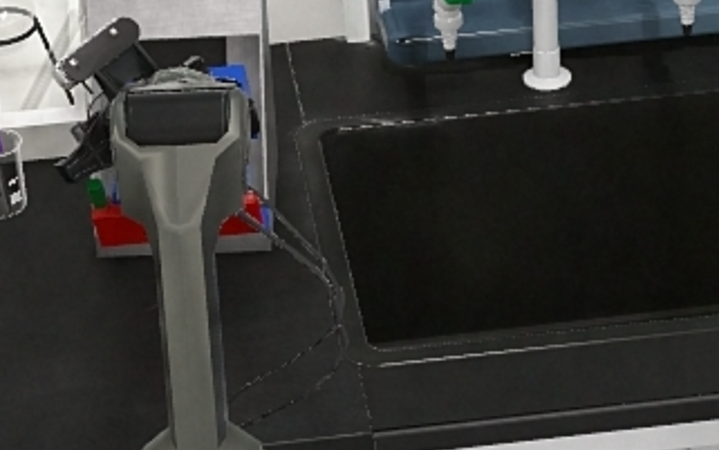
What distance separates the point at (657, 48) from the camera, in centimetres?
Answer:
272cm.
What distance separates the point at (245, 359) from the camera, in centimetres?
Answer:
226cm.
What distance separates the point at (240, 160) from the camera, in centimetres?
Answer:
181cm.
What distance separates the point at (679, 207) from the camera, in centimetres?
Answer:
269cm.
